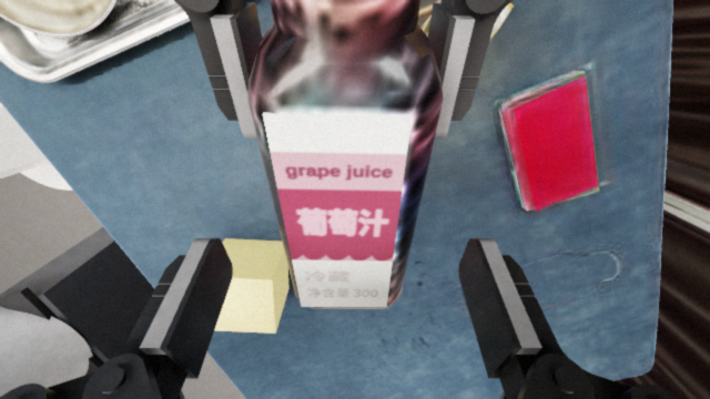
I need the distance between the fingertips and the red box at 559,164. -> 10.8 inches
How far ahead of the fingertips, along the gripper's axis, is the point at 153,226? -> 6.2 inches
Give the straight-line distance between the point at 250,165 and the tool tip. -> 9.0 inches
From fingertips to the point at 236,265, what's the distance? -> 8.9 inches
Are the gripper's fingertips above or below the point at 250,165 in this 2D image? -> below
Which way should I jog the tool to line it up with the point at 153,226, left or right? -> left
